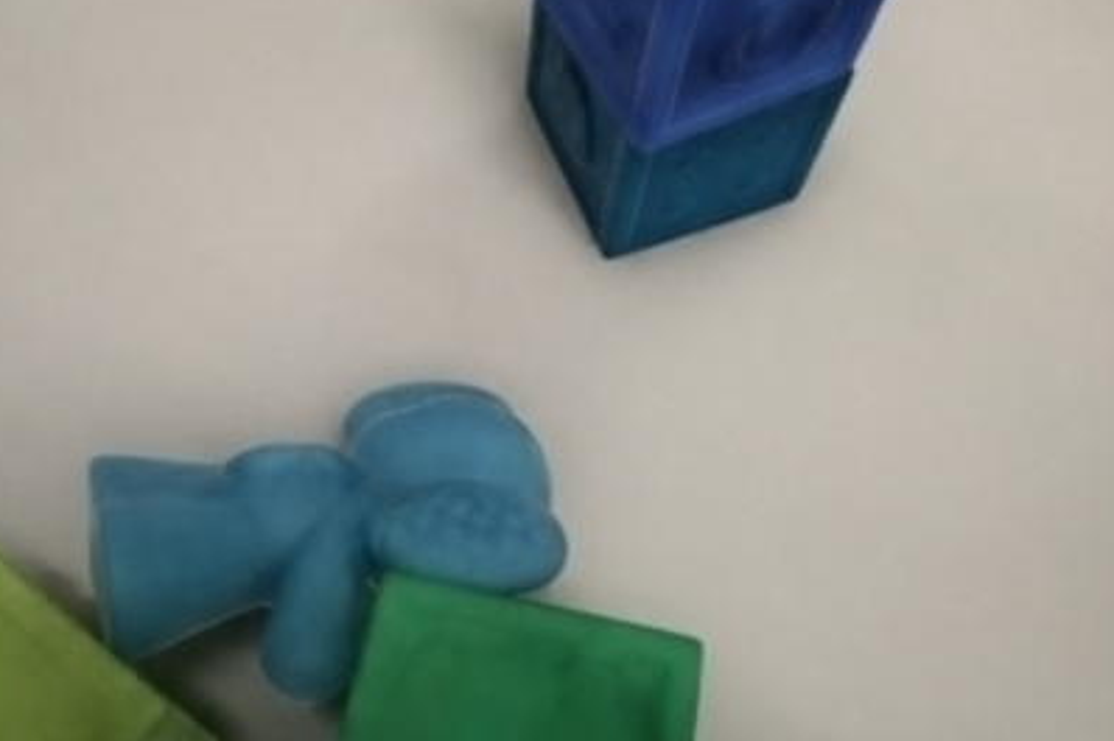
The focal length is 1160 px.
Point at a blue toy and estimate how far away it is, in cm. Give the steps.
Pixel: (452, 468)
Edge pixels: (98, 605), (551, 496)
Span in the image = √((551 − 98)² + (605 − 496)²) = 466 px
Real span ≈ 8.2 cm
Distance from the camera = focal length × real span ÷ span in the image = 1160 × 8.2 ÷ 466 = 20.4 cm
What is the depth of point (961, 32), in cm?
32.9
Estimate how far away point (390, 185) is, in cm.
29.4
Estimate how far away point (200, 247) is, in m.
0.28
